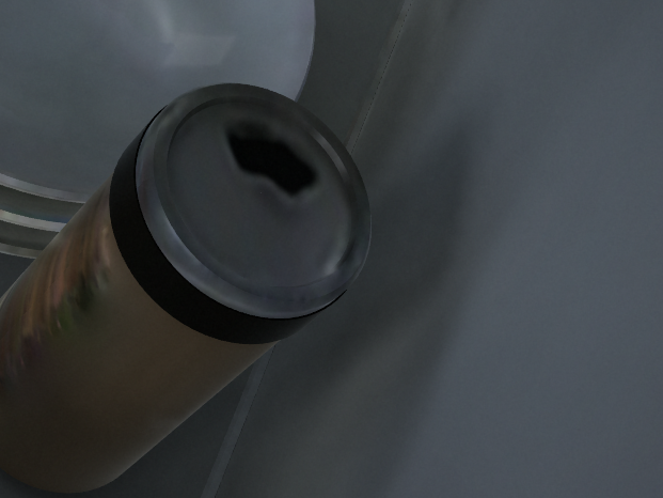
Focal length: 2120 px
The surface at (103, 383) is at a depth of 19.5 inches.
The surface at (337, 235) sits 18.7 inches from the camera.
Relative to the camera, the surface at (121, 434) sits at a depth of 20.3 inches.
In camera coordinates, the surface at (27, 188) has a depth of 20.5 inches.
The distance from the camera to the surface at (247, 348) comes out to 18.8 inches.
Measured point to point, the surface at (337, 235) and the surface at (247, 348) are 1.3 inches apart.
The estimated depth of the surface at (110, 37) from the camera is 22.9 inches.
